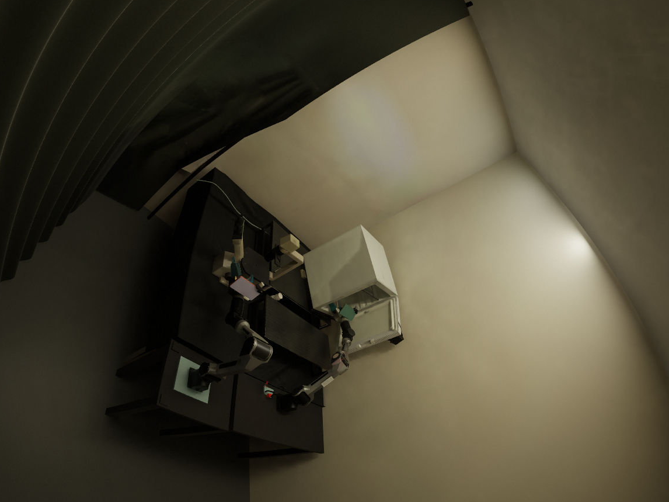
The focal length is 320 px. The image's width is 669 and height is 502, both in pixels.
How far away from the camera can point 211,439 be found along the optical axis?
176.9cm

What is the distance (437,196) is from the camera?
2351 millimetres

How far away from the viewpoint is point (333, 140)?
199.2cm

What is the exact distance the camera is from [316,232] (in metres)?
2.581

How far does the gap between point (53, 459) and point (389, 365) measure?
197.3cm

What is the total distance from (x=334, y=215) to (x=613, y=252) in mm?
1942

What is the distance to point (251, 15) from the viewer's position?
42.11 inches

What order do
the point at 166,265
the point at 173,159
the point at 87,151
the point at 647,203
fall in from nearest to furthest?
the point at 647,203, the point at 87,151, the point at 166,265, the point at 173,159

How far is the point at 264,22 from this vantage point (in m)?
1.226

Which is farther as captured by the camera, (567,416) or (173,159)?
(173,159)

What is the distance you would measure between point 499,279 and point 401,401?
35.91 inches

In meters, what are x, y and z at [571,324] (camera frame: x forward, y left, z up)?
(1.291, -1.230, -0.374)

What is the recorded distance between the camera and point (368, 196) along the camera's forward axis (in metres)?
2.351

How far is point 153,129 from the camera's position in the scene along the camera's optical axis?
62.12 inches

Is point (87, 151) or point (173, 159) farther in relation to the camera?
point (173, 159)

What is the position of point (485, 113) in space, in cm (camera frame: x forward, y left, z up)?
(187.7, -104.5, 95.7)

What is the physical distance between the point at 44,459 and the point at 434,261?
2.570m
